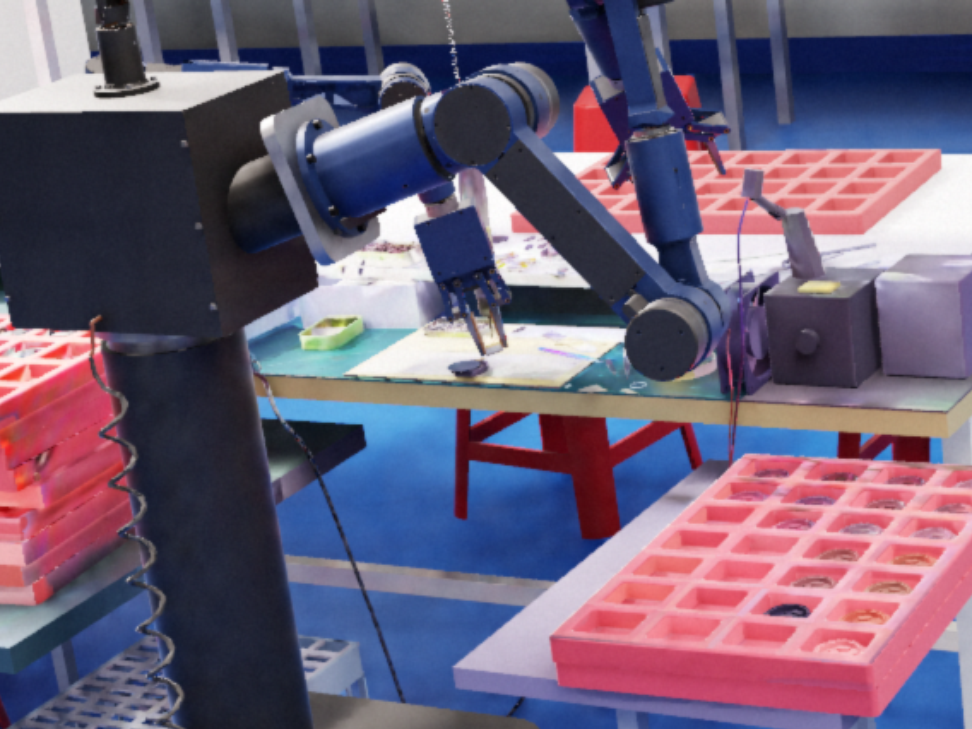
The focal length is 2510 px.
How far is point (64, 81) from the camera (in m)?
2.78
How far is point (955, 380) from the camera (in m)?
3.00
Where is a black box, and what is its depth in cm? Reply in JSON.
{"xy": [830, 334], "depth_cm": 300.6}
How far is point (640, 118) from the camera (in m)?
2.48
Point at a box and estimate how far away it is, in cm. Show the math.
Position in the image: (918, 332)
Edges: (936, 255), (936, 378)
Size in the image = 378 - 255 = 123 px
True size ~ 15.6 cm
Depth = focal length * true size / size in the image = 2510 * 15.6 / 123 = 318.3 cm
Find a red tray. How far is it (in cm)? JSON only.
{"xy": [723, 557], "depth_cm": 272.5}
